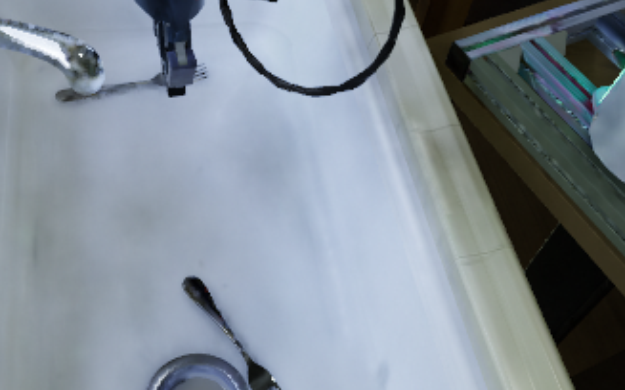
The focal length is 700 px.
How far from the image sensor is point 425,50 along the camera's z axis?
31.94 inches

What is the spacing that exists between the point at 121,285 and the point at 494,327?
413 mm

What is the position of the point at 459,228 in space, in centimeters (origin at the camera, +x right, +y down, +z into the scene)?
(13.7, 3.2, 67.4)

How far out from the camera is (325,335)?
0.785m

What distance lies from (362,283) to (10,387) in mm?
381

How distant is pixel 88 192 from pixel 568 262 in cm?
66.8

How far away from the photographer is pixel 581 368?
1641 mm

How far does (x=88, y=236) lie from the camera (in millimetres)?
820

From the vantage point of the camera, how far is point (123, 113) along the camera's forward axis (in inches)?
36.94

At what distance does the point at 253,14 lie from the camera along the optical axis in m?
1.012

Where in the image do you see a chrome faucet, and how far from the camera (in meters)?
[35, 41], 0.482 meters

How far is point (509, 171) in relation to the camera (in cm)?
197.6

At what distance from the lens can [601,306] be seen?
1.748m

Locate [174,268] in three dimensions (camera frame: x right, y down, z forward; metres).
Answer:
(-0.163, 0.087, 0.811)
